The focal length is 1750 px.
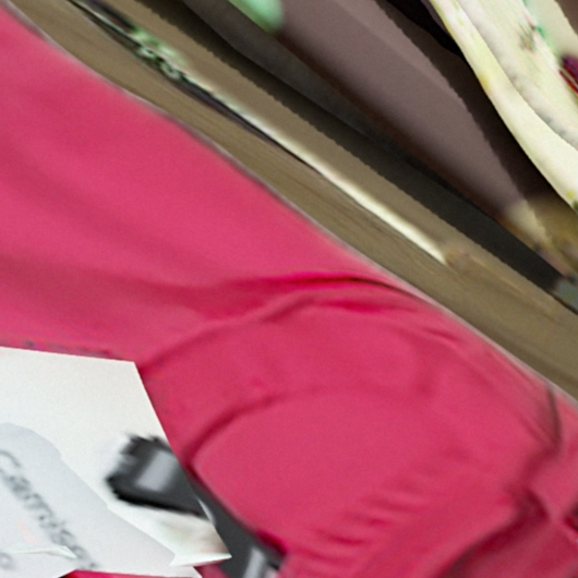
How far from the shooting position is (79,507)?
0.28m

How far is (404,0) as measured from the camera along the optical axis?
0.42m

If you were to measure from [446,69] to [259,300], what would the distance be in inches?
4.09

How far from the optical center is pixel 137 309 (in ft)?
1.05

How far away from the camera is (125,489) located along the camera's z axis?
0.928ft

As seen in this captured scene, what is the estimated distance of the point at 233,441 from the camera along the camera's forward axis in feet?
1.03

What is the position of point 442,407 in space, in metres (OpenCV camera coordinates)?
(0.029, 0.023, 0.336)

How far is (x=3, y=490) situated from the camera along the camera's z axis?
0.27 metres

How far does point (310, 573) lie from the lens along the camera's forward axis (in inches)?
11.93

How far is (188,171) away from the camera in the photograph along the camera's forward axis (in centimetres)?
36.0

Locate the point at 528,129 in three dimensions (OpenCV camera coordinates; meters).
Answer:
(0.055, -0.037, 0.402)

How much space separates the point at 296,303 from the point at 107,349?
48 millimetres

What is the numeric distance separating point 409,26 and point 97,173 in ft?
0.35

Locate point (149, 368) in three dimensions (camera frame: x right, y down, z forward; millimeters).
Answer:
(-25, 14, 313)

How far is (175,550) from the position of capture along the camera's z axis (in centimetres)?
27.8

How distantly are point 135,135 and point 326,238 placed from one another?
45 millimetres

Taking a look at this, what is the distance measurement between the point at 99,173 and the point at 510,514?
0.10 metres
